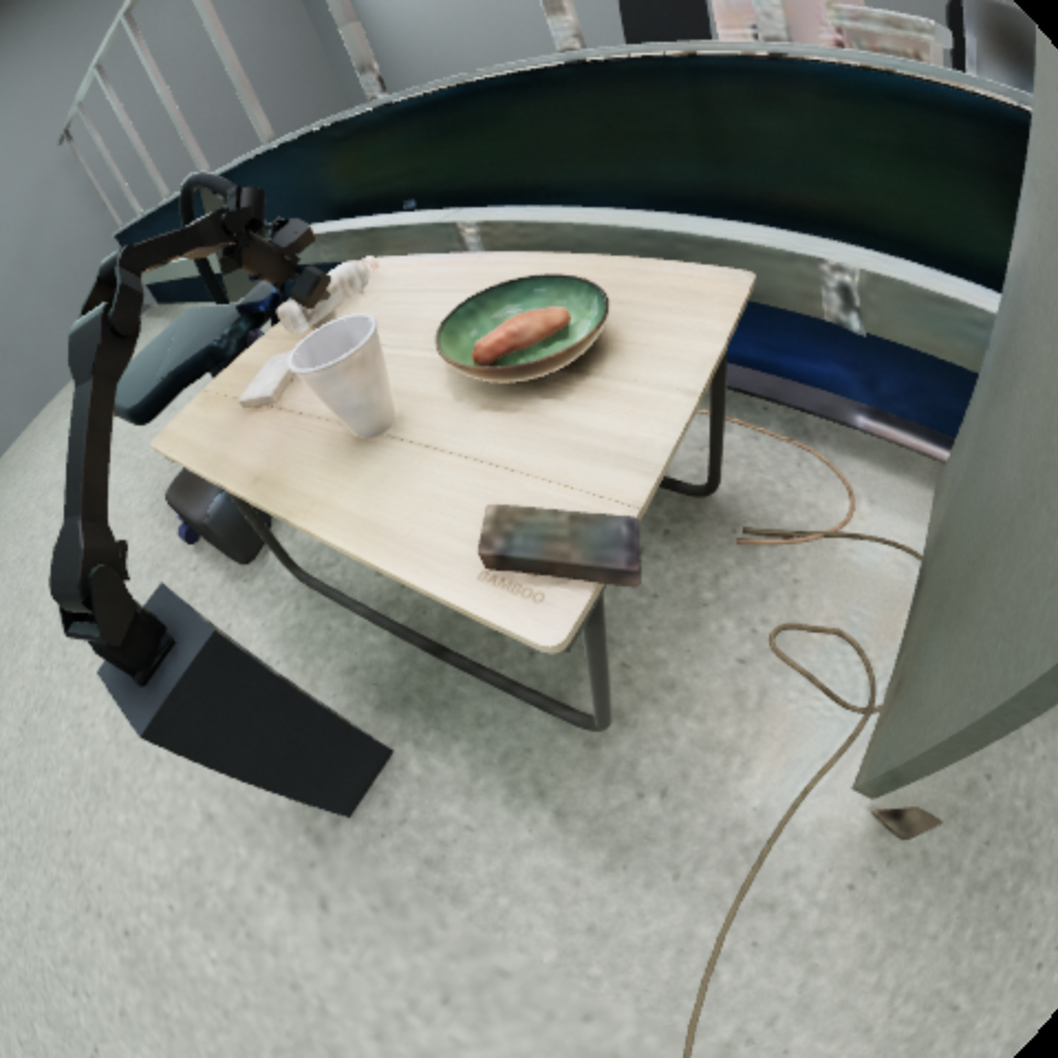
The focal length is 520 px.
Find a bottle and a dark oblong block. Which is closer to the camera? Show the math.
Bottle: at (349, 276), depth ≈ 83.9 cm
Dark oblong block: at (554, 545), depth ≈ 38.6 cm
Depths: 38.6 < 83.9
Closer: dark oblong block
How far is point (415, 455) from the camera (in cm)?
53.7
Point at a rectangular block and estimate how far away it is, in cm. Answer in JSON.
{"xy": [274, 371], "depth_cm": 73.4}
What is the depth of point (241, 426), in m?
0.698
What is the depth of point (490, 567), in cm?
41.5
